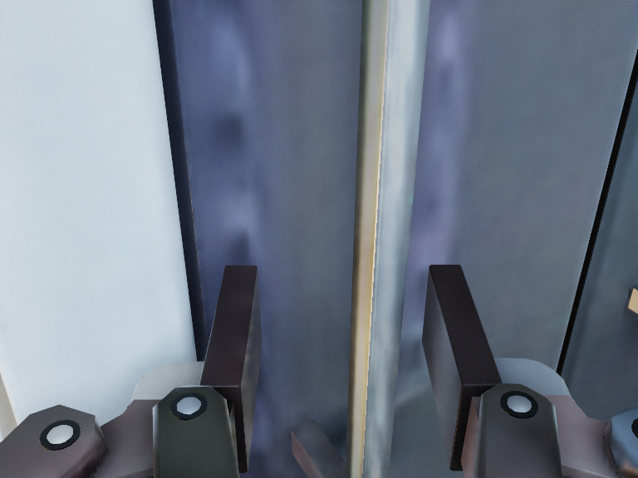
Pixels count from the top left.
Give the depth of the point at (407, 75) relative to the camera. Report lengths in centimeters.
About 11.5 cm from the camera.
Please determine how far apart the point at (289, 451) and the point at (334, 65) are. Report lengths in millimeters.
128 mm or so.
